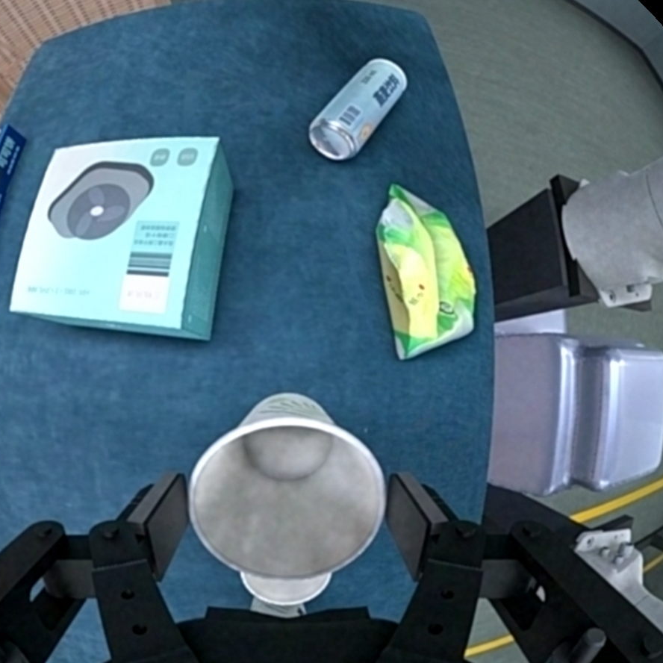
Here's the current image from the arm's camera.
(1) Which has more distance from the camera: the light blue drink can at (364, 111) or the teal green product box at (142, 234)?
Solution: The light blue drink can
(2) Tell me which of the spot at pixel (455, 313) and the paper cup at (331, 505) sits nearer to the lens.
Solution: The paper cup at (331, 505)
(3) What's the range from the camera to the spot at pixel (218, 472), in mm?
Solution: 134 mm
(4) Can you tell how far the spot at pixel (404, 121) is from the camera, in mm?
Solution: 370 mm
(5) Which of these is closer to the viewer: the spot at pixel (498, 567) or the spot at pixel (110, 16)?
Solution: The spot at pixel (498, 567)
(6) In three-dimensional space, how far apart are the light blue drink can at (364, 111) and the paper cup at (331, 505), in mm?
Solution: 346 mm
